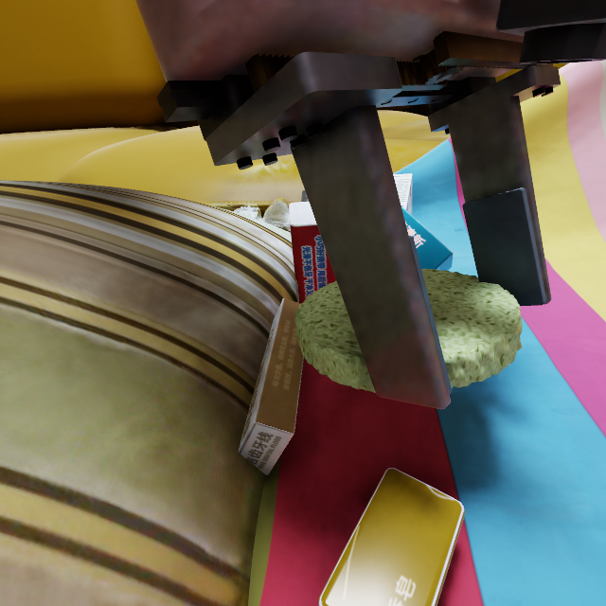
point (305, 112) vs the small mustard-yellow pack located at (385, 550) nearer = Point (305, 112).
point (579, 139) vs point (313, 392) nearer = Point (313, 392).
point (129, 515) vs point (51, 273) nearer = Point (129, 515).
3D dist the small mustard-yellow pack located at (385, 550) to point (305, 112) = 11.1 centimeters.
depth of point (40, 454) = 10.2 centimeters.
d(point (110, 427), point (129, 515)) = 2.6 centimeters.
